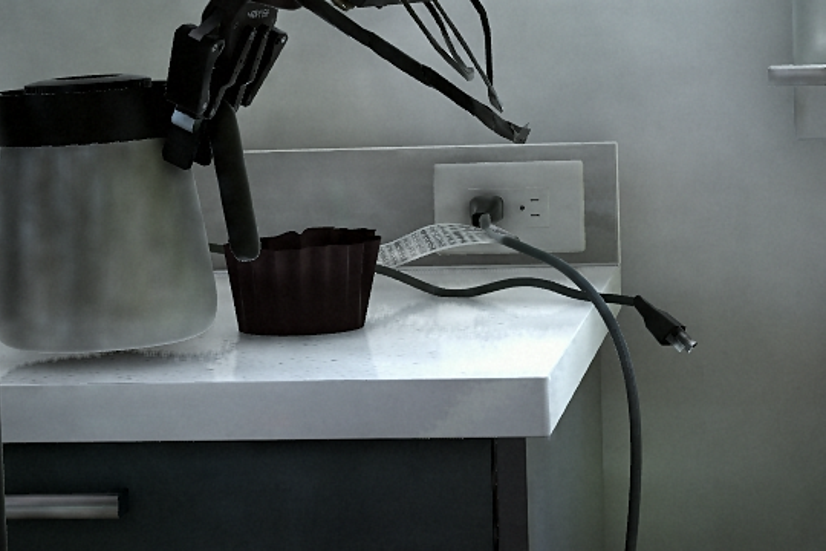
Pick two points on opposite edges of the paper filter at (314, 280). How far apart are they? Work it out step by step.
Real span ≈ 10.3 cm
Endpoints: (231, 289), (374, 275)
Span in pixels = √((374 − 231)² + (289 − 275)²) = 144 px
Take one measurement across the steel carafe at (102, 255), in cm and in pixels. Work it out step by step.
Real span ≈ 17.2 cm
Endpoints: (91, 92), (109, 350)
Span in pixels = √((109 − 91)² + (350 − 92)²) = 259 px
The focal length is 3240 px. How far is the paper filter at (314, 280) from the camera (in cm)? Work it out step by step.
Distance from the camera = focal length × real span / span in pixels = 3240 × 10.3 / 144 = 231.8 cm
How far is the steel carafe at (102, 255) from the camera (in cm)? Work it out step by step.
Distance from the camera = focal length × real span / span in pixels = 3240 × 17.2 / 259 = 215.2 cm
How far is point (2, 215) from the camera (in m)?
2.195
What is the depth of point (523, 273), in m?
2.646
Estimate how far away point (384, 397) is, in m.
2.069
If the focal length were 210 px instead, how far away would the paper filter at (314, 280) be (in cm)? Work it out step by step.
Distance from the camera = focal length × real span / span in pixels = 210 × 10.3 / 144 = 15.0 cm
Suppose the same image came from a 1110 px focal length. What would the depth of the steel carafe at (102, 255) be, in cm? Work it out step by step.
Distance from the camera = focal length × real span / span in pixels = 1110 × 17.2 / 259 = 73.7 cm
